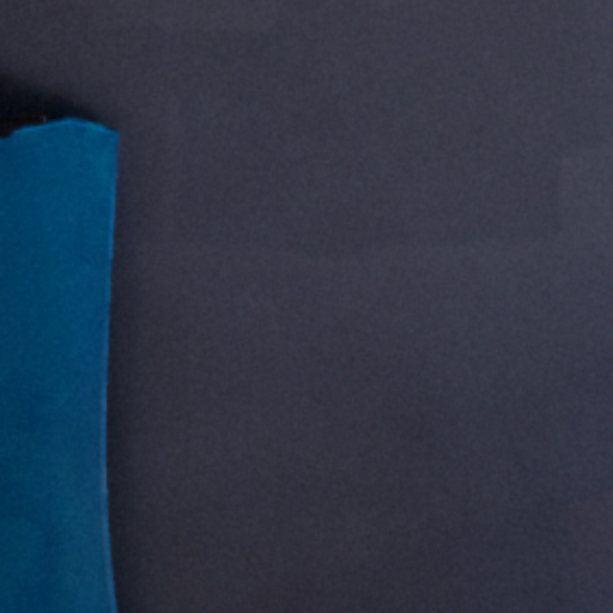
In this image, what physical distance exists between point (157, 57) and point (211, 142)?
1.6cm

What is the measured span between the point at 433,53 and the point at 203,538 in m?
0.095

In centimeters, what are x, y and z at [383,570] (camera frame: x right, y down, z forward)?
(1.4, 4.9, 21.6)

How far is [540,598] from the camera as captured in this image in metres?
0.217

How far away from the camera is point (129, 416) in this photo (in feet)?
0.683

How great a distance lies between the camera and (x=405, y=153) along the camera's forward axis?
192mm

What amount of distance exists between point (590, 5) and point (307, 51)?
4.5 centimetres

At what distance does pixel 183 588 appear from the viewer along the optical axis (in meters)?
0.218

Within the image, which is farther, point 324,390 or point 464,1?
point 324,390

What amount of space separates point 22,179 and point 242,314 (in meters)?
0.042

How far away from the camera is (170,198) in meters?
0.196

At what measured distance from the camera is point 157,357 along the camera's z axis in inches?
8.06

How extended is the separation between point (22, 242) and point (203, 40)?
0.043 metres

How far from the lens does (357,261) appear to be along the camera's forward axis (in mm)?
198

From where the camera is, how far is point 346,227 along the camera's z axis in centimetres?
19.7

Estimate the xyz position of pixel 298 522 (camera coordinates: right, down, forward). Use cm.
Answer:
(-0.1, 3.9, 21.3)

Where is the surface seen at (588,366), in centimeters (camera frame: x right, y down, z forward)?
(4.9, 1.0, 20.2)

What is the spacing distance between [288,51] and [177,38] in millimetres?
18

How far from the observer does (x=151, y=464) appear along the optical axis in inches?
8.30
